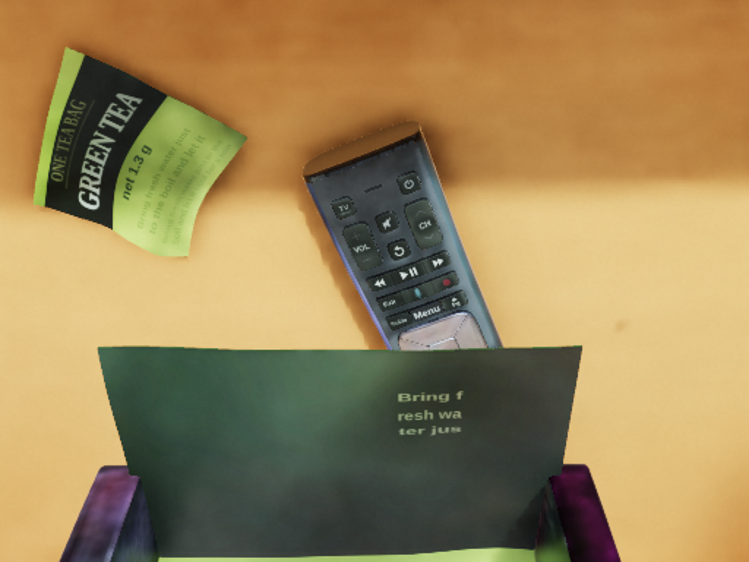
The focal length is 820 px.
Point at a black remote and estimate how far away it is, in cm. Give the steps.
Pixel: (422, 256)
Opposite edges: (348, 273), (457, 231)
Apparent size = sqrt((457 - 348)^2 + (273 - 231)^2) = 117 px
Actual size: about 4.8 cm
Depth = focal length * actual size / apparent size = 820 * 4.8 / 117 = 33.6 cm
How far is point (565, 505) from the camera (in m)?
0.12
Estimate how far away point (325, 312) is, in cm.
37.5
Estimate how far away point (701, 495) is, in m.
0.44
